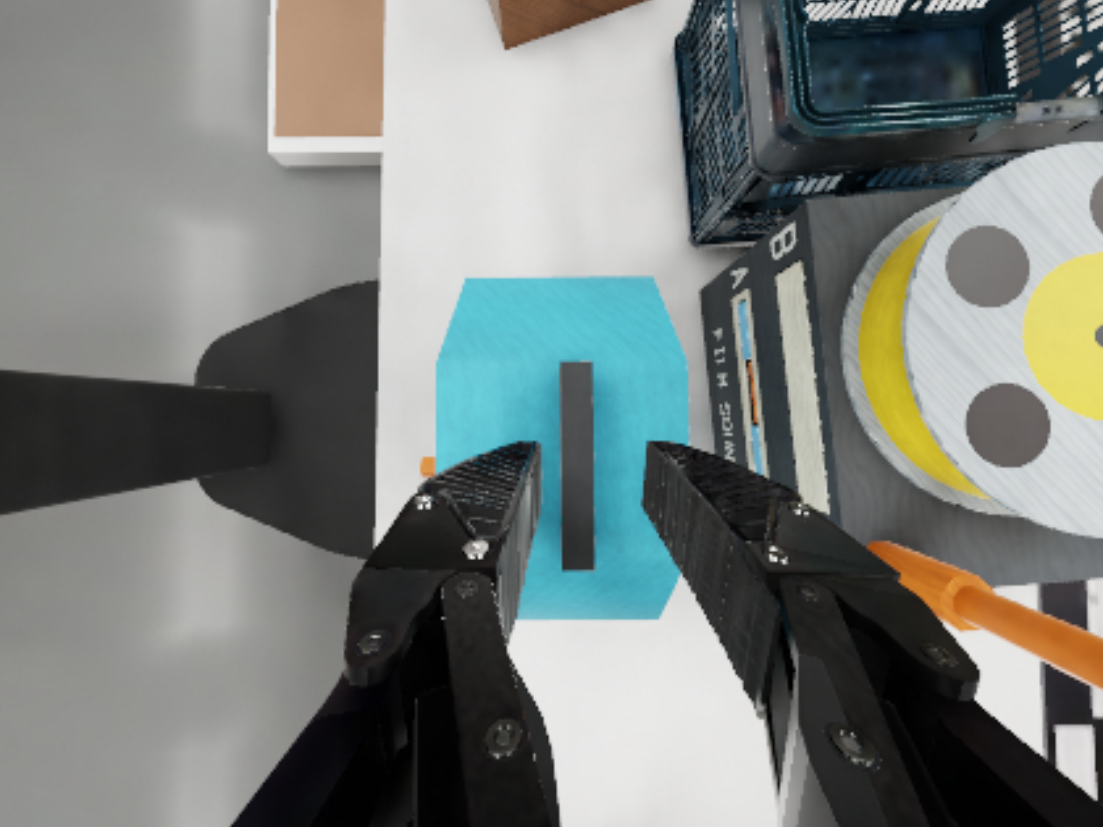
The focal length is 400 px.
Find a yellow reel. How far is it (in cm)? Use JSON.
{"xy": [1062, 329], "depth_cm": 17.2}
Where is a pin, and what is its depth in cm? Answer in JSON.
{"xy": [986, 613], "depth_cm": 15.1}
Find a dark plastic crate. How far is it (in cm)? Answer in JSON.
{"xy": [757, 106], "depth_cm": 24.5}
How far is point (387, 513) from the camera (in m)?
0.37
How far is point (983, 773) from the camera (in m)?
0.05
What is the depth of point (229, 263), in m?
1.14
